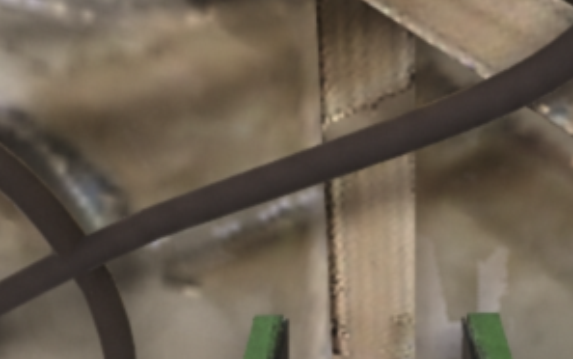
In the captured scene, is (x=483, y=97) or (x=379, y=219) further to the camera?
(x=379, y=219)

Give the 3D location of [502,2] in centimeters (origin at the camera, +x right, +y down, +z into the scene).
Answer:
(3.8, -3.1, 10.5)

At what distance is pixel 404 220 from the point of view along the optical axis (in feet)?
0.498

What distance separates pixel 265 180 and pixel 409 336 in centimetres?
6.7

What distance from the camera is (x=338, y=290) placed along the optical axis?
161mm

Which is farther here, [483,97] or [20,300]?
[20,300]

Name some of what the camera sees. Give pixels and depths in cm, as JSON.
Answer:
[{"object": "short wooden batten", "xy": [371, 288], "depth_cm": 16.0}]

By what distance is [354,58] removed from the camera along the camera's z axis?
0.138m

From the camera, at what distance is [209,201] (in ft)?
0.426

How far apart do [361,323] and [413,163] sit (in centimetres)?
4.5

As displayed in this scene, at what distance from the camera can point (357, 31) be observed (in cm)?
13.6

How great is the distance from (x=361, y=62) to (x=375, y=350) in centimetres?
7.6

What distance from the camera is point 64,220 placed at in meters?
0.143

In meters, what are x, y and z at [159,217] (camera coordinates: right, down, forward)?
(-0.026, 0.007, 0.135)

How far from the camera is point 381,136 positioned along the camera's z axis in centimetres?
11.3

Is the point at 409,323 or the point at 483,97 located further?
the point at 409,323

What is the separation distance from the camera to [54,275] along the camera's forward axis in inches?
5.79

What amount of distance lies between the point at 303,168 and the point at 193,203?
0.083ft
